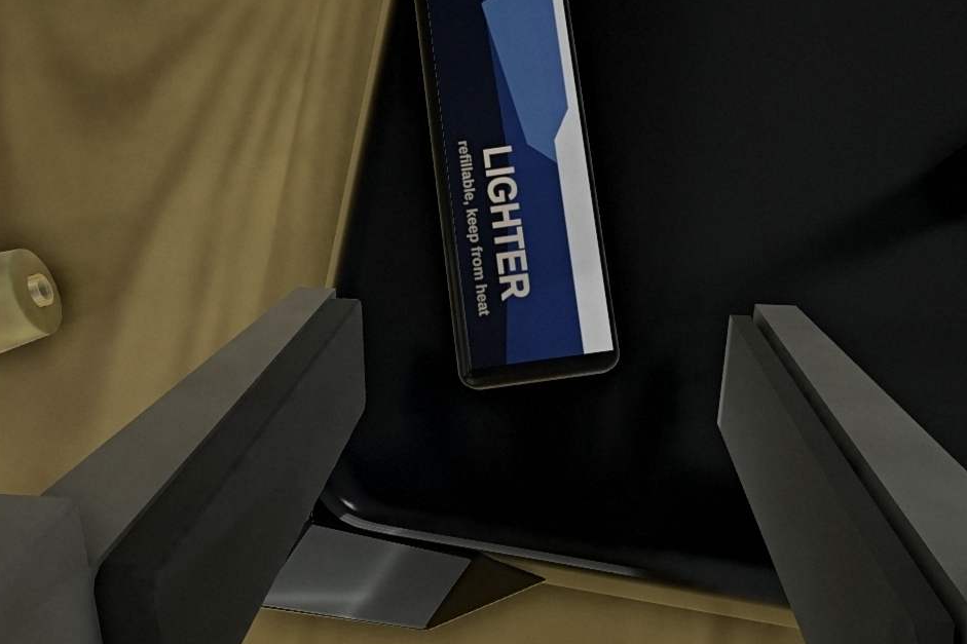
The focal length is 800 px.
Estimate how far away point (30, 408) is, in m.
0.140
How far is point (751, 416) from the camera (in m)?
0.070
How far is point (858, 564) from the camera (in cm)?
4.5
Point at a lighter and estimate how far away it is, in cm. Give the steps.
Location: (522, 123)
Opposite edges: (426, 104), (580, 83)
Span in the image = √((580 - 426)² + (104 - 83)²) = 155 px
Actual span ≈ 2.1 cm
Distance from the camera = focal length · actual span / span in the image = 800 · 2.1 / 155 = 10.8 cm
